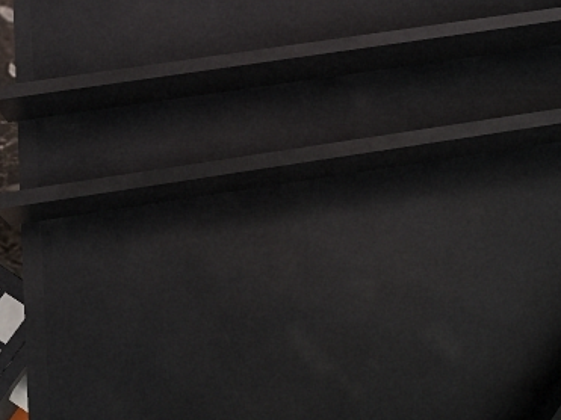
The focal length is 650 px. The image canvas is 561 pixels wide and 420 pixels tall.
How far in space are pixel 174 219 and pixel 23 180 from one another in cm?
1.7

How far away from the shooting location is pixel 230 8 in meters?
0.077

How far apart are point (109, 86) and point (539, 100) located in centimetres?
4.7

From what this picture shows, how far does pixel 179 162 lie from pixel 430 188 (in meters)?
0.027

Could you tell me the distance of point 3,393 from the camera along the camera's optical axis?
0.175 metres

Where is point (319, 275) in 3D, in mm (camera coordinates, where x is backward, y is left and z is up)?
(-66, -4, -7)

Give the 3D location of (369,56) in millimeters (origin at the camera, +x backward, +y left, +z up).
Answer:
(-71, -10, 17)

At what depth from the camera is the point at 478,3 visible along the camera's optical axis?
0.078 metres

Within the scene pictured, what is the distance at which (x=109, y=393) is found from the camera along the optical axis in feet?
0.203

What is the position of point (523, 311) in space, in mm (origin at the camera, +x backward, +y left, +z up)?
(-66, -24, -10)

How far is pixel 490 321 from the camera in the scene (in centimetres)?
6.5

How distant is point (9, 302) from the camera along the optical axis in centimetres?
18.1

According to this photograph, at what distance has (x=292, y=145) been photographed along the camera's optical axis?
71 mm

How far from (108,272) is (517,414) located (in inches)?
1.64

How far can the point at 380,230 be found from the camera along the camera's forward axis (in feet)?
0.224

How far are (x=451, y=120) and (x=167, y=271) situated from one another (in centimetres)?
3.5

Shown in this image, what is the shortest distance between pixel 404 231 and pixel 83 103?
0.121ft

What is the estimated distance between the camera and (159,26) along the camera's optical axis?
7.5 cm
